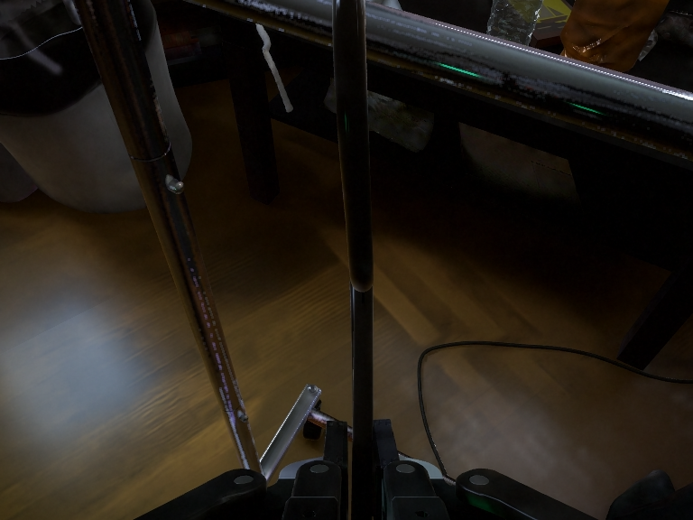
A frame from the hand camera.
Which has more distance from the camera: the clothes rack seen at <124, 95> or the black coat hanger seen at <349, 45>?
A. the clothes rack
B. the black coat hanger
A. the clothes rack
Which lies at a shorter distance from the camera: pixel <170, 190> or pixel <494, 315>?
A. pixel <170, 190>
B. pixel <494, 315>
A. pixel <170, 190>
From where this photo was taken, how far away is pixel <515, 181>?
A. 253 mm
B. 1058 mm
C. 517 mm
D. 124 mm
B. 1058 mm
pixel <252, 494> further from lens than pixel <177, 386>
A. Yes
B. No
B. No
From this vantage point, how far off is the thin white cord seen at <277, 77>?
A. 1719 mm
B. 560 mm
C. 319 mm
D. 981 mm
D. 981 mm
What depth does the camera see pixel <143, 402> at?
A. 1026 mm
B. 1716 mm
A. 1026 mm
